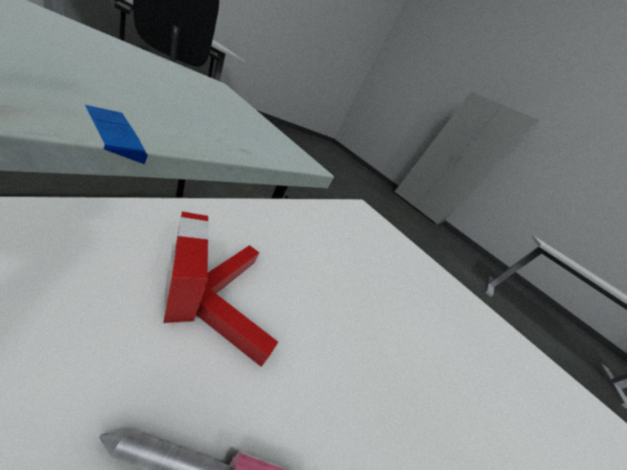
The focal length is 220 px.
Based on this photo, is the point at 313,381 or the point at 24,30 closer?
the point at 313,381

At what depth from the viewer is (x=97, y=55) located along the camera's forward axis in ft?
1.342

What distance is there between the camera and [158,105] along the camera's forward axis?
14.37 inches

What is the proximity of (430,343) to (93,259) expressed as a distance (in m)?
0.290

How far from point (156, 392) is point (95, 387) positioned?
0.079 feet

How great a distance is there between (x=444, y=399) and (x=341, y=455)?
0.111 meters

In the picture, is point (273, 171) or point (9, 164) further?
point (273, 171)

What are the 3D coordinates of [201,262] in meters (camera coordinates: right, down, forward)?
(-0.062, 0.015, 0.120)

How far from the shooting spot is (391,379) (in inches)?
6.70

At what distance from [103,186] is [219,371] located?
4.892 ft

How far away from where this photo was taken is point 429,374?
0.192 meters

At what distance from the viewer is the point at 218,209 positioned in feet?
0.757

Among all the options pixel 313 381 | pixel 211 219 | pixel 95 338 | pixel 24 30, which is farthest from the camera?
pixel 24 30

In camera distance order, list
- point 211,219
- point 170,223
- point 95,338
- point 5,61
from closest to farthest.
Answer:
point 95,338 < point 170,223 < point 211,219 < point 5,61

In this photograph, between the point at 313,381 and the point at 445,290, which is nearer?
the point at 313,381

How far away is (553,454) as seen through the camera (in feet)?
0.618

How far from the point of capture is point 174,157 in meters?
0.272

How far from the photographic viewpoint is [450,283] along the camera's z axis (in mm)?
365

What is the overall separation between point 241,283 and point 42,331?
0.100 meters

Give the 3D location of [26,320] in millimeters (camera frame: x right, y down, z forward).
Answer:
(-135, 40, 103)

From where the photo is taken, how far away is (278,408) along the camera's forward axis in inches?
4.81

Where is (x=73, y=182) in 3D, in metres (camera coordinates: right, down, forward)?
(-1.179, -0.258, 1.069)

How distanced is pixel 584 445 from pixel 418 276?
0.704 ft
